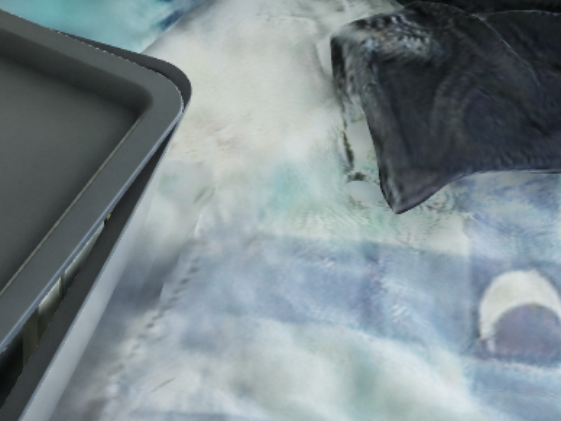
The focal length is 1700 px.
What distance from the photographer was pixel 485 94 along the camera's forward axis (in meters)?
1.05

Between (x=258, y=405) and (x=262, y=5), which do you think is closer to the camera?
(x=258, y=405)

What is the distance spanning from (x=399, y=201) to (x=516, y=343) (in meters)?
0.12

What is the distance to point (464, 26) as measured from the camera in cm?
110.9

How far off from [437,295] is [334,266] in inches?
2.46

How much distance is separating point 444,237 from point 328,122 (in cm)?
11.9

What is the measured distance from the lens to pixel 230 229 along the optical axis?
1.00 metres

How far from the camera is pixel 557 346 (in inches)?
38.20

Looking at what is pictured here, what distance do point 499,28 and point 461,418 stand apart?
30.1 centimetres

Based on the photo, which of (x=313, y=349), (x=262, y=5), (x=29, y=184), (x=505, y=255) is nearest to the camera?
(x=29, y=184)

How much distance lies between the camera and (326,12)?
1.17m

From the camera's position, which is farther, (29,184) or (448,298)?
(448,298)

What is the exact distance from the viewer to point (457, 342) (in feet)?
3.20

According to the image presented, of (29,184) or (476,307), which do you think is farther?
(476,307)

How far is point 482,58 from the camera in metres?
1.09

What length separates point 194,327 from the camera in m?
0.95

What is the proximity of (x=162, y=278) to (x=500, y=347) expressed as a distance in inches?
7.75

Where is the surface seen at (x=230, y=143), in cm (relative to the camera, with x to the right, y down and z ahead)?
(-3.0, -4.1, 104.1)

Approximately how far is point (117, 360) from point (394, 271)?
17.3 cm

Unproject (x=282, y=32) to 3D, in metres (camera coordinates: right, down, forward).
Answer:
(0.001, -0.119, 1.141)

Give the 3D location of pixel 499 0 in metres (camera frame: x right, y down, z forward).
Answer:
(0.146, -0.140, 1.144)

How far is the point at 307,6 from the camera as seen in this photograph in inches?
46.50

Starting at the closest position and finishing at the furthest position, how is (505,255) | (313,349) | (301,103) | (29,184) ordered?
(29,184) → (313,349) → (505,255) → (301,103)
